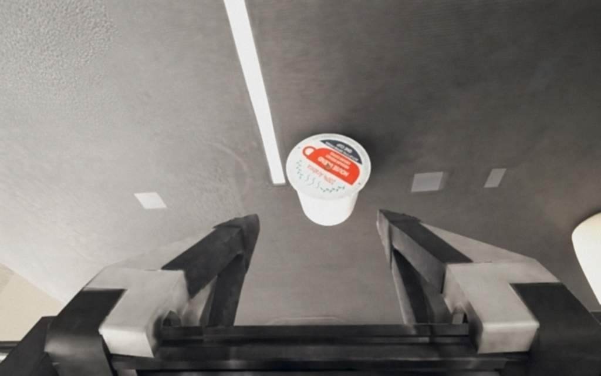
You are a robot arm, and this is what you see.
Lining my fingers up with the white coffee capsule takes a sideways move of 11 mm right.
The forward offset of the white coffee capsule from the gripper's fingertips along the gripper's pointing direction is 35 mm.
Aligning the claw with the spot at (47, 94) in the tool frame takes 160 mm left and 50 mm up.
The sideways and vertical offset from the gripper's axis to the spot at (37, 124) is 180 mm left and 29 mm up.
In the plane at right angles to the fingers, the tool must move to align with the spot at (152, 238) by 152 mm left and 95 mm down.
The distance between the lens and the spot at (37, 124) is 205 mm.
